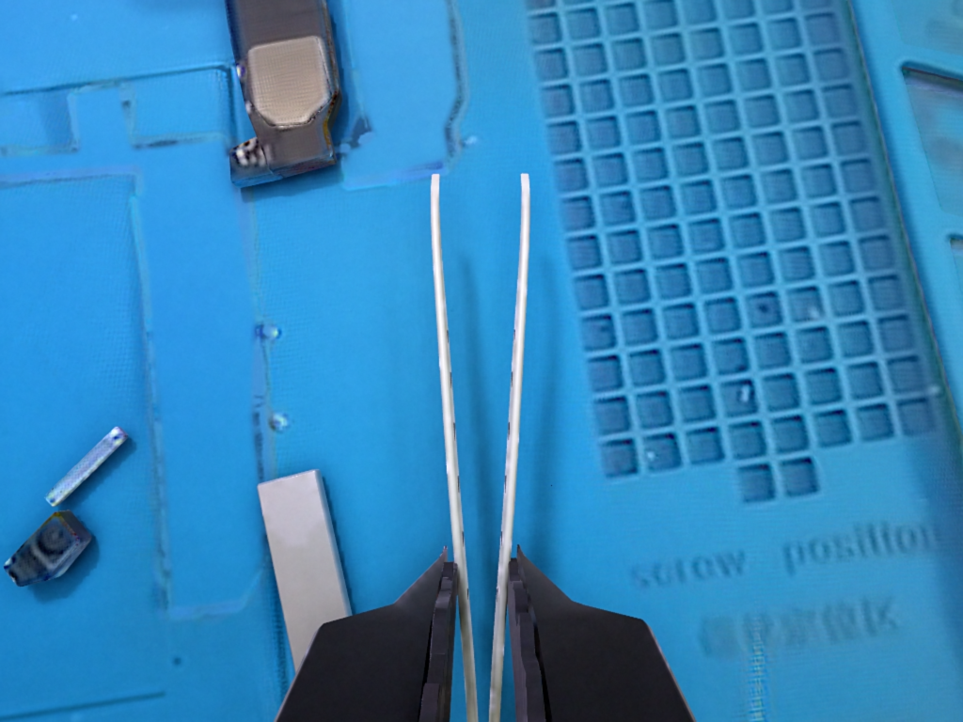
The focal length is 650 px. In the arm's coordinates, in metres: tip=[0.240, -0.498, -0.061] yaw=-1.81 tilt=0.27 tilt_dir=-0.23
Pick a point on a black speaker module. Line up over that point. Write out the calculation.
Black speaker module: pixel (301, 70)
Spot straight below the gripper: (482, 546)
Error right in the image ≈ -0.035 m
Error up in the image ≈ 0.090 m
Image right, in the arm's axes = (cos(yaw), sin(yaw)) = (cos(-1.81), sin(-1.81)) = (-0.237, -0.972)
Image up, in the arm's axes = (-sin(yaw), cos(yaw)) = (0.972, -0.237)
Move = error right × image right + error up × image up = -0.035 × (-0.237, -0.972) + 0.090 × (0.972, -0.237) = (0.096, 0.013) m
Goal = tip + move = (0.240, -0.498) + (0.096, 0.013) = (0.336, -0.485) m
Distance to move = √(0.096² + 0.013²) = 0.097 m
Lined up before the move (within 0.02 m)? 0.097 ≥ 0.02, so no
